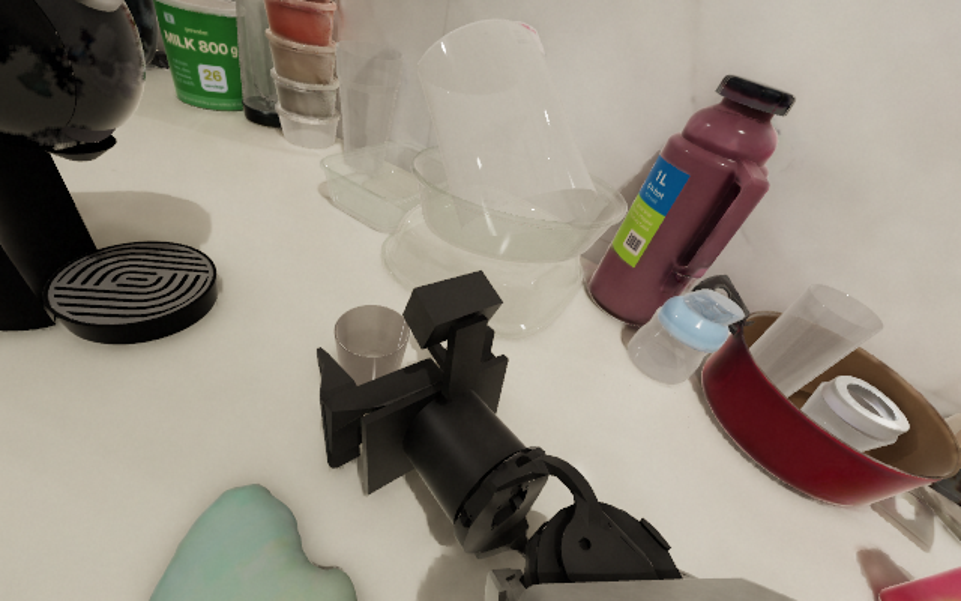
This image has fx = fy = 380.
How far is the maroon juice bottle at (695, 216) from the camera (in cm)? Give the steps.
Actual size ≈ 10.3 cm
Edge pixels: (641, 187), (732, 237)
Size in the image = √((732 - 641)² + (237 - 187)²) = 104 px
Distance from the camera = focal length × actual size / size in the image = 380 × 10.3 / 104 = 37.6 cm
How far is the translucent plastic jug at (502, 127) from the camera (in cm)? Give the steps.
Actual size ≈ 12.7 cm
Edge pixels: (439, 151), (562, 106)
Size in the image = √((562 - 439)² + (151 - 106)²) = 131 px
Distance from the camera = focal length × actual size / size in the image = 380 × 12.7 / 131 = 36.8 cm
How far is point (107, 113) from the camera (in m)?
0.219
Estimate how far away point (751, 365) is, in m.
0.341
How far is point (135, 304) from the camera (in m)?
0.297
